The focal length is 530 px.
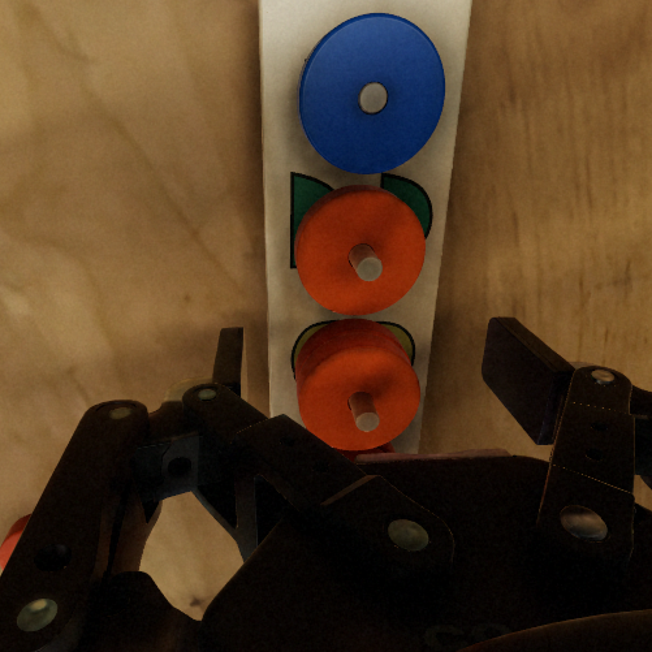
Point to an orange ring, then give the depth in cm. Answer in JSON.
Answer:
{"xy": [329, 273], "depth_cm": 15.1}

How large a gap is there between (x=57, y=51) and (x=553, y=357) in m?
0.154

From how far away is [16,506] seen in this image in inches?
7.74

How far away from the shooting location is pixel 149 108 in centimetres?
14.7

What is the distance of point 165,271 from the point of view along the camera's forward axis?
0.166 m

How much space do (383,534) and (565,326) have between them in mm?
146

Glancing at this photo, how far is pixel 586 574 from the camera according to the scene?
7.3 cm

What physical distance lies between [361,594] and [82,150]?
13.9 cm

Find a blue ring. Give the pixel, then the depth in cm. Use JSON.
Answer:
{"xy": [340, 56], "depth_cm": 12.8}

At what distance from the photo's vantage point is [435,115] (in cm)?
13.7

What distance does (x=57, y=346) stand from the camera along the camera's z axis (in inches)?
6.76

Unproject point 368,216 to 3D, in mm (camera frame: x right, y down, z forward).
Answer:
(11, -30, 145)

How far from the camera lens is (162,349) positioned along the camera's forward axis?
17.7cm

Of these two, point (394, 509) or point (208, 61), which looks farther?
point (208, 61)

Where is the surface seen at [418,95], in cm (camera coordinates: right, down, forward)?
(2.2, -5.7, 13.5)

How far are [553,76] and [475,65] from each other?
0.076 feet

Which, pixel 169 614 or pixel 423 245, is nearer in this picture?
pixel 169 614

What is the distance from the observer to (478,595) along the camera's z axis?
0.073 m

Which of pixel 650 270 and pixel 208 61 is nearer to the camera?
pixel 208 61
